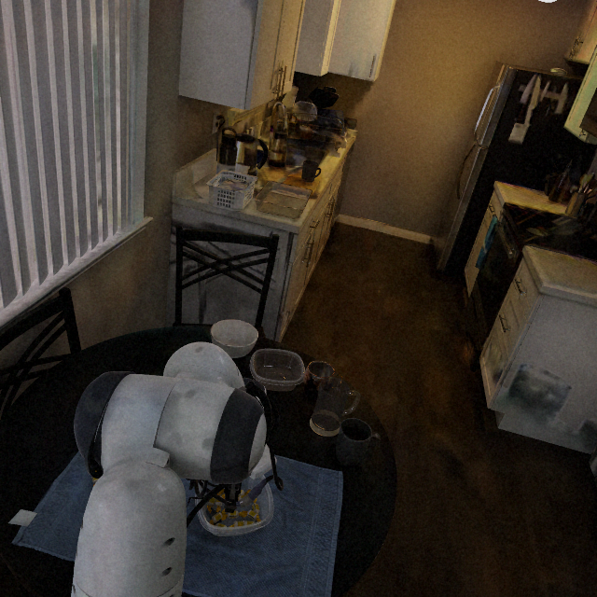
Prompt: Seen from the camera, which is farther off, the clear glass seen at (x=339, y=389) or the chair seen at (x=253, y=241)?
Response: The chair.

Prompt: Would a ruler show the gray mug seen at (x=350, y=446) as wider than 0.07m? Return a boolean.
Response: True

Prompt: Quick one: the gray mug seen at (x=350, y=446) or the empty clear plastic container seen at (x=290, y=364), which is farther out from the camera?
Response: The empty clear plastic container.

Prompt: What's the length of the vector from the clear glass seen at (x=339, y=389) to the empty clear plastic container seen at (x=290, y=364)?
Response: About 0.27m.

Prompt: How far is the gray mug seen at (x=350, y=446) located from the clear plastic container seen at (x=268, y=504)?
Response: About 0.28m.

